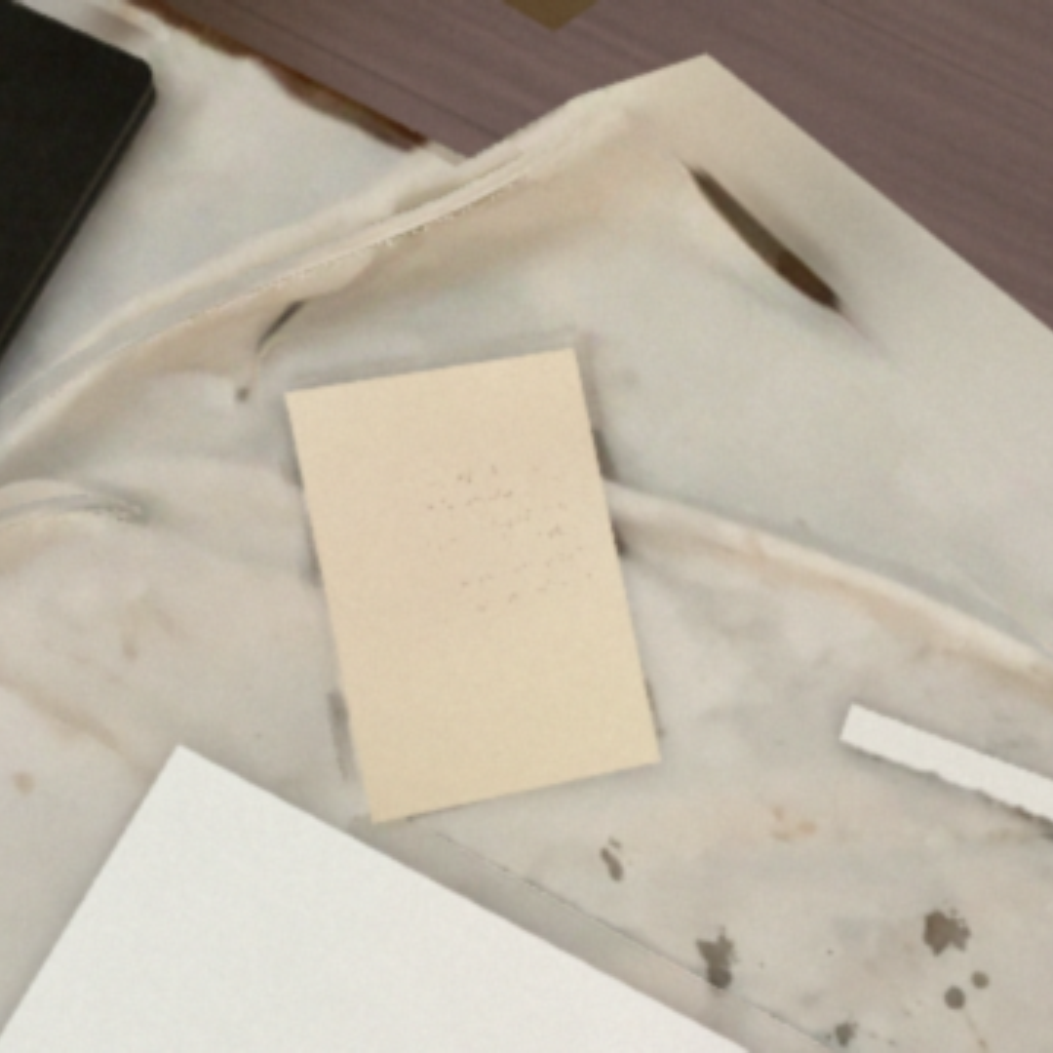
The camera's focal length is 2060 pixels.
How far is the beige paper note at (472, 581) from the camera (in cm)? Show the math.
Actual size ≈ 22.2 cm
Edge pixels: (430, 371), (516, 792)
Size in the image = √((516 − 430)² + (792 − 371)²) = 430 px
Distance from the camera = focal length × actual size / size in the image = 2060 × 22.2 / 430 = 106.4 cm
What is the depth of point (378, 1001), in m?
0.951
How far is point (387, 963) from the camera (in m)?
0.957
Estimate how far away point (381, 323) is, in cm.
108.6
